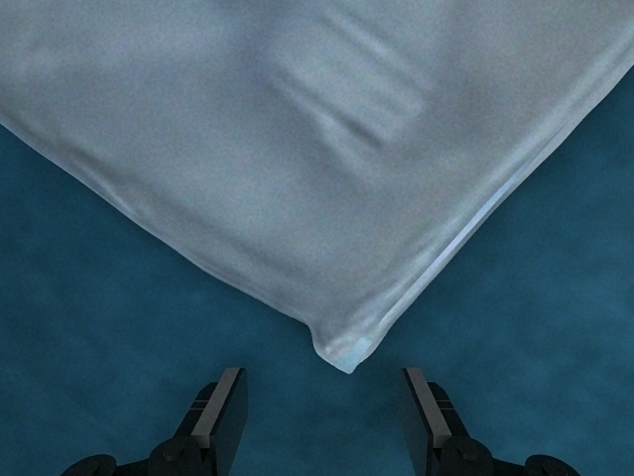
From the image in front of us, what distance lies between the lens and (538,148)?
0.120 metres

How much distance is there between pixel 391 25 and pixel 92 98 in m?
0.091

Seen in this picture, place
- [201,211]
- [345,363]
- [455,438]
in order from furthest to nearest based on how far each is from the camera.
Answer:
[345,363] > [201,211] > [455,438]

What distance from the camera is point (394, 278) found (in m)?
0.129

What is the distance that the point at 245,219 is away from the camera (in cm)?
11.7

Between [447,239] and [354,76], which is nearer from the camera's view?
[354,76]

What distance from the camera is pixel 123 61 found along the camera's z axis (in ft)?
0.350

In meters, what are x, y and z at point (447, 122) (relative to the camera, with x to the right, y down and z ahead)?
(0.040, -0.036, 0.110)

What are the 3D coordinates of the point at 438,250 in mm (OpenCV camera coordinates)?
(44, 5, 129)

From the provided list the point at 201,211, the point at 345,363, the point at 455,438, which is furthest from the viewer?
the point at 345,363

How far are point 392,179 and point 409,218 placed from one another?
0.050ft

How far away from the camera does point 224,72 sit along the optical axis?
0.108 meters

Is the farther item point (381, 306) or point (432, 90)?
point (381, 306)

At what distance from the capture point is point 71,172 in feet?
0.417

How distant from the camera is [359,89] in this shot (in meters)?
0.106

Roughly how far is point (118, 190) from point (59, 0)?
5.4cm

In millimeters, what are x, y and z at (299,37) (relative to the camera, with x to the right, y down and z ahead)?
(-5, -57, 103)

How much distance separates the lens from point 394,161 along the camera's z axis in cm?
11.1

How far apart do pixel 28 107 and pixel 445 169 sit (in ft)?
0.428

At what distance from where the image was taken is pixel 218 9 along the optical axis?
0.344 ft

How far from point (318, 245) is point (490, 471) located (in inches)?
2.96
